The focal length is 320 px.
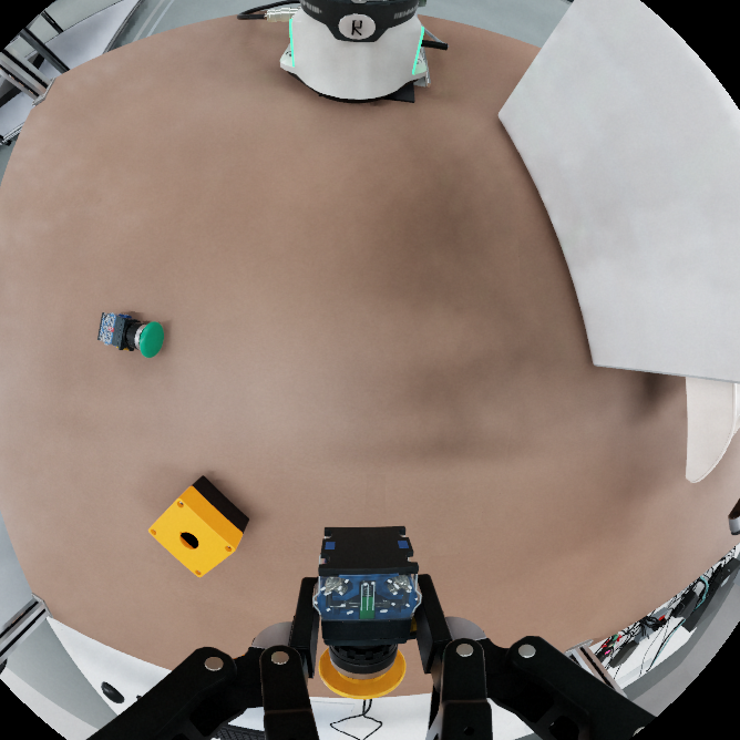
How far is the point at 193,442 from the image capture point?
12.57 inches

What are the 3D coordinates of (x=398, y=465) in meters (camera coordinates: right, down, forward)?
(0.032, 0.105, 0.342)

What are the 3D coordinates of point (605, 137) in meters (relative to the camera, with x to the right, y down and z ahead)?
(0.221, -0.208, 0.185)

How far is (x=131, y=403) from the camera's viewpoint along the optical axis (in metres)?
0.308

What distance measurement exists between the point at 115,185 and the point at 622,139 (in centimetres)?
56.9

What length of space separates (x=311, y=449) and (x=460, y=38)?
644 mm

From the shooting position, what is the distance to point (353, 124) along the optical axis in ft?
1.000

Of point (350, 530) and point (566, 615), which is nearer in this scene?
point (350, 530)

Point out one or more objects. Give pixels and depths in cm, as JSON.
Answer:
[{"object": "green push button", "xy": [121, 324], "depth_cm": 27.0}, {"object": "orange box", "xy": [204, 543], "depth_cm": 26.4}, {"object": "yellow push button", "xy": [350, 571], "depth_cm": 8.8}]

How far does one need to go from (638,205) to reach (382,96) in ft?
1.025

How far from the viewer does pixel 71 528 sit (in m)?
0.309

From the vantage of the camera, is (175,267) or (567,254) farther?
(567,254)

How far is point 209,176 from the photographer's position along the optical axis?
295 millimetres

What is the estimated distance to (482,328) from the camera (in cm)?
33.8

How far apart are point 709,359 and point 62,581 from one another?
0.973 metres

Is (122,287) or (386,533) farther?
(122,287)

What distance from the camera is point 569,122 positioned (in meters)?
0.213

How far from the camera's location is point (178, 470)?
1.050 feet
